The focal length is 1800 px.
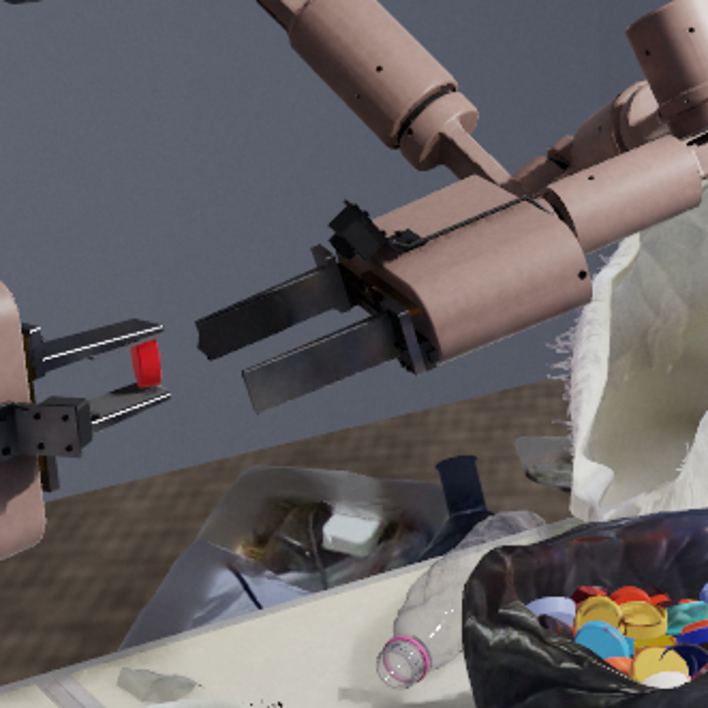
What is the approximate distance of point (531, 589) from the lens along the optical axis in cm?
95.5

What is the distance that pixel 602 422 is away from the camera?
1444 mm

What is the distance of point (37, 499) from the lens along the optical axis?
3.028 ft

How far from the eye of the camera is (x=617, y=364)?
1482mm

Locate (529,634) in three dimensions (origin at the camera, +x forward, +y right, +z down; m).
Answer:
(0.859, 0.083, 0.132)

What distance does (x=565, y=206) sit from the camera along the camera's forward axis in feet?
3.41

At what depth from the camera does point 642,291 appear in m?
1.49

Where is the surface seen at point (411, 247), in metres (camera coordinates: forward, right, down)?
(1.014, 0.032, -0.060)

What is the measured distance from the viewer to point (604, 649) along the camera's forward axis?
0.93 meters

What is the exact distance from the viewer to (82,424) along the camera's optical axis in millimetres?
897

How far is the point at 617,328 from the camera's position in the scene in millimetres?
1484

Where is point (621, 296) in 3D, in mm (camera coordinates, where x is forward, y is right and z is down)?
(1450, 214, -46)
